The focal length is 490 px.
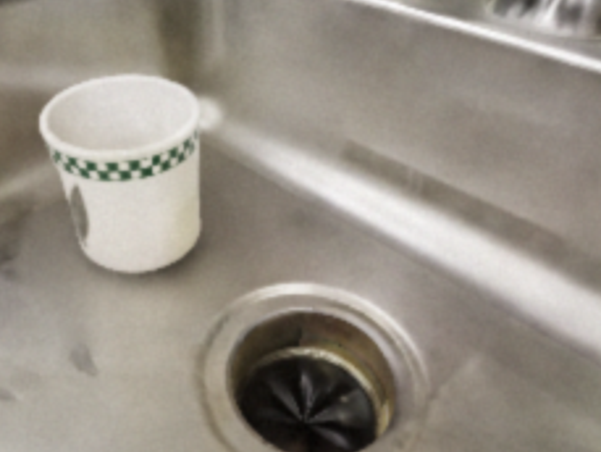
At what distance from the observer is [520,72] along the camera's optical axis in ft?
0.834

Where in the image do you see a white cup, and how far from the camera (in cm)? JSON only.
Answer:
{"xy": [148, 224], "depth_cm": 25.4}

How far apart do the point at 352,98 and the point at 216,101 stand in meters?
0.125

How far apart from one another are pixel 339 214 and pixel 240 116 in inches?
4.69

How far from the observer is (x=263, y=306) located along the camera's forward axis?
28.6 centimetres

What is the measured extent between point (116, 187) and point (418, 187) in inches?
7.27

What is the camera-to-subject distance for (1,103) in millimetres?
287

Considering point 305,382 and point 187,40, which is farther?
point 187,40

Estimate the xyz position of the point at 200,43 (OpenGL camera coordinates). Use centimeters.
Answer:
(-7.8, 13.8, -37.1)

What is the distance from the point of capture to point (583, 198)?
0.267m

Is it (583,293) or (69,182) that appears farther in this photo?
(583,293)

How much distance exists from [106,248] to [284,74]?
173 millimetres

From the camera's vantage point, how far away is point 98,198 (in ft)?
0.774

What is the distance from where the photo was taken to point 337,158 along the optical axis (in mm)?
348

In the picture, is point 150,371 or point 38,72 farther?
point 38,72

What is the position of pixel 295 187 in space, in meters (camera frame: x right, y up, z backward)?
(-0.007, 0.027, -0.348)

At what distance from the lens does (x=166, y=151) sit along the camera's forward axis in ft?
0.754

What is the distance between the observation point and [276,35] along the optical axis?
1.093 feet
